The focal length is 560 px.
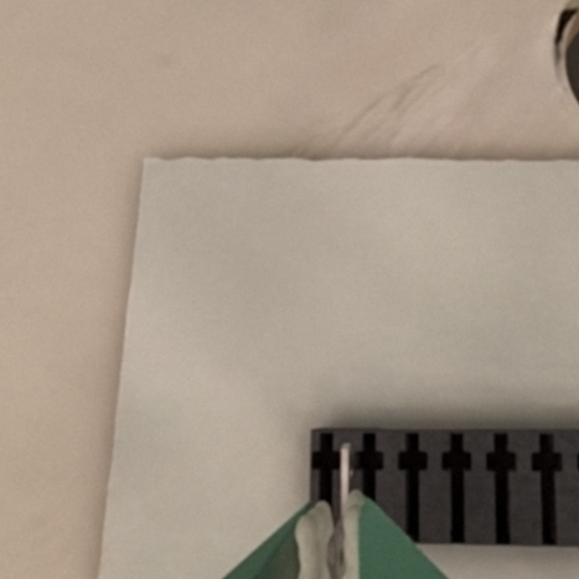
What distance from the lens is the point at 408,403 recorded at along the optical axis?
20.0 cm

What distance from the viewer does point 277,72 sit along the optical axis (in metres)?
0.262

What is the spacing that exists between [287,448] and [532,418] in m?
0.092

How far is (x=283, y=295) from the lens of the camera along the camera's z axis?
0.224 metres

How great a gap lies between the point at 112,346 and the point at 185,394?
49 mm

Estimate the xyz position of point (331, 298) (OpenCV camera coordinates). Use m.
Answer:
(0.019, 0.005, 0.218)

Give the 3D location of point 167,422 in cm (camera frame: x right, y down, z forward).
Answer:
(-4.4, 5.3, 22.8)

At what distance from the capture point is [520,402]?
0.187 m

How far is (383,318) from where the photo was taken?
20.9 cm

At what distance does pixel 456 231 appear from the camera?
208 mm

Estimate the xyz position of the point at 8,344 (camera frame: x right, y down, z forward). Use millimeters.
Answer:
(-116, 26, 274)

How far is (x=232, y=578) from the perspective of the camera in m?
0.106

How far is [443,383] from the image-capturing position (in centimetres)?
19.7

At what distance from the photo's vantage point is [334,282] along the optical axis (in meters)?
0.219
